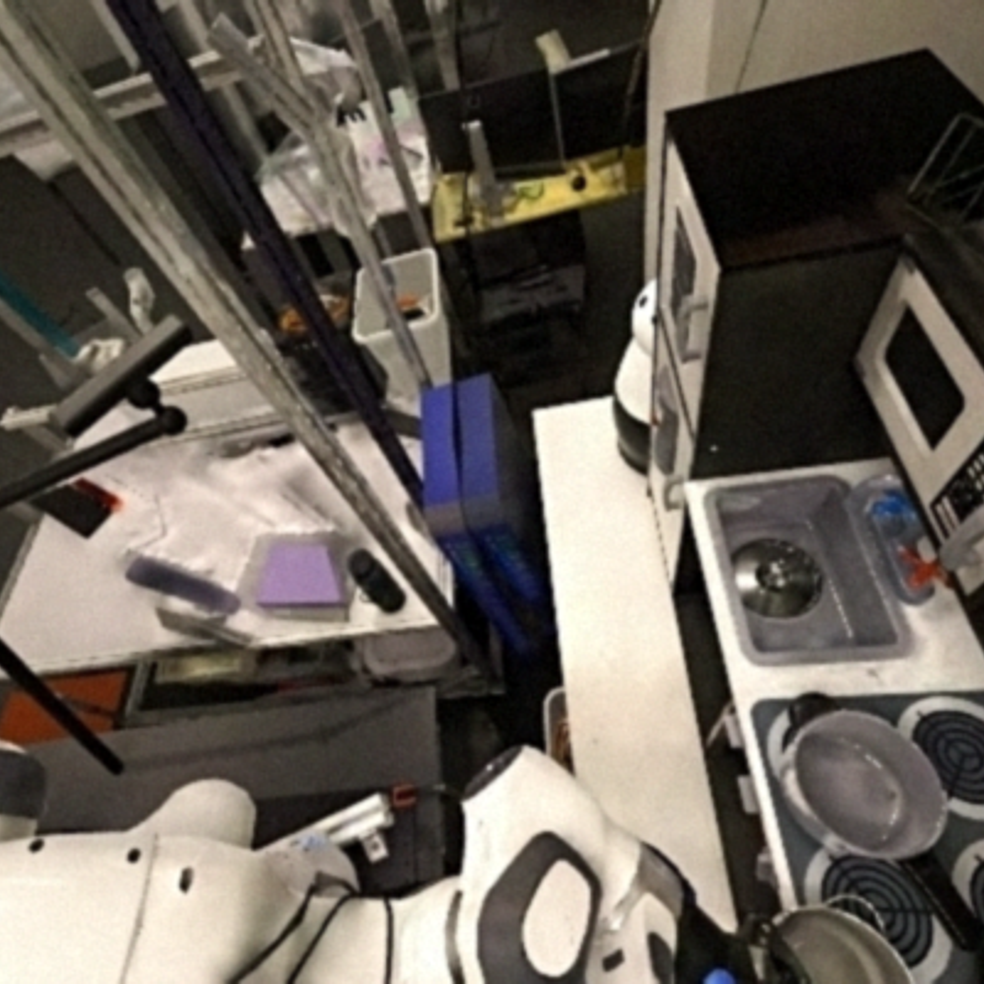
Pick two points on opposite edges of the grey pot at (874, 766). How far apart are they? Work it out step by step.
Real size ≈ 10.7 cm
Edges: (866, 855), (934, 767)
Size in the image = √((934 − 866)² + (855 − 767)²) = 111 px
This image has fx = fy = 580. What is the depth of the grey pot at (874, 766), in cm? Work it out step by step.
Depth = focal length × real size / size in the image = 580 × 10.7 / 111 = 55.9 cm
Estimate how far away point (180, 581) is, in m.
1.761
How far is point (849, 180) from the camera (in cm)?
56.9
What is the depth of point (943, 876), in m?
0.500
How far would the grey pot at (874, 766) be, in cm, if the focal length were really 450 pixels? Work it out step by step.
Depth = focal length × real size / size in the image = 450 × 10.7 / 111 = 43.4 cm
